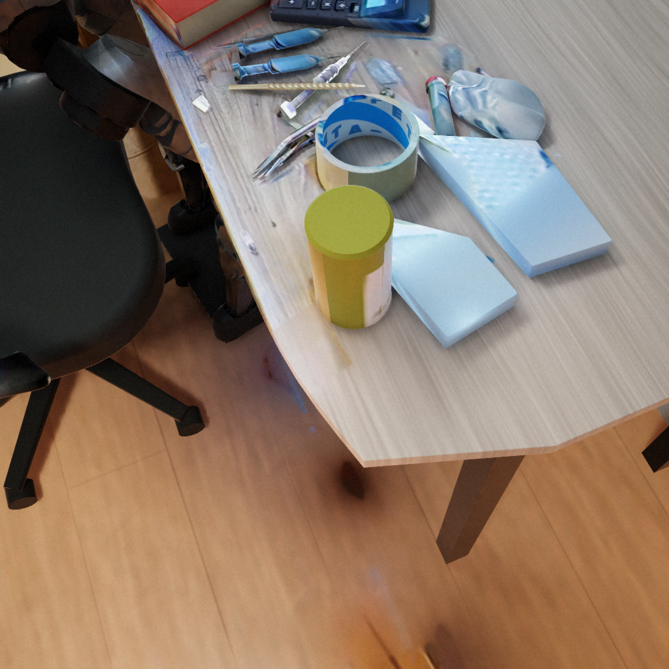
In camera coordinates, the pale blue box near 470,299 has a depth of 63.2 cm.
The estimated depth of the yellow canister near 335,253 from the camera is 54.7 cm.
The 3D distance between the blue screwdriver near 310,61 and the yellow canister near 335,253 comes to 31.5 cm.
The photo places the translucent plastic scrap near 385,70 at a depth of 77.5 cm.
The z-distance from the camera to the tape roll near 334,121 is 70.6 cm.
